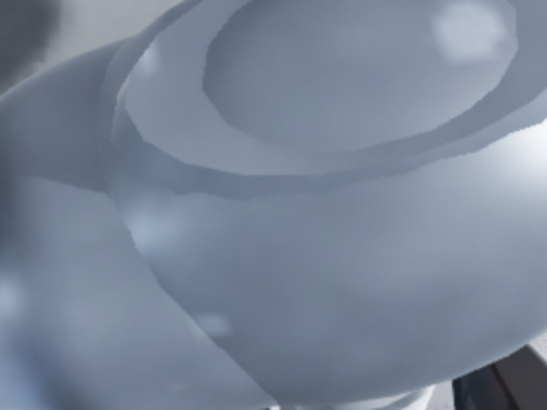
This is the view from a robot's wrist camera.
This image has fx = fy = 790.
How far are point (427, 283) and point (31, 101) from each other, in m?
roughly 0.026 metres
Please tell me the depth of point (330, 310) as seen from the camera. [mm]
roughly 43 millimetres
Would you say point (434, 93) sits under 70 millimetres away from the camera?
yes
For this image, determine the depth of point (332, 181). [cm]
roughly 4.0 centimetres
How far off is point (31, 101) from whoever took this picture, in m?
roughly 0.049 metres
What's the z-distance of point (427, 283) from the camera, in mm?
roughly 42 millimetres
